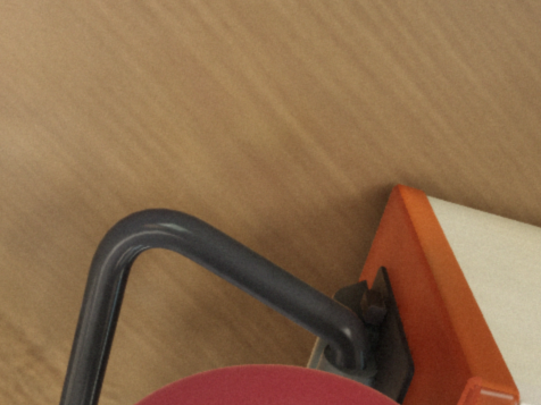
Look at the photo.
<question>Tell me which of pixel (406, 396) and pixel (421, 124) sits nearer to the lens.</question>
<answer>Pixel (406, 396)</answer>
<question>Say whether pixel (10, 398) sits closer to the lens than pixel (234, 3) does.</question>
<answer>No</answer>
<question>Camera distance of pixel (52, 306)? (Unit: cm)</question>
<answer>21.7 centimetres</answer>
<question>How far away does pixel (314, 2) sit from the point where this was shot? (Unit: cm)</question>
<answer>18.7 centimetres</answer>
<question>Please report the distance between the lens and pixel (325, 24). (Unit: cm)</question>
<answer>18.9 centimetres</answer>
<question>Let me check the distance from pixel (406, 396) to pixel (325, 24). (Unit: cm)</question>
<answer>8.7 centimetres</answer>
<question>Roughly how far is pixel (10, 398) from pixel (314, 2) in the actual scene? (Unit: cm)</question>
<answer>13.6 centimetres</answer>
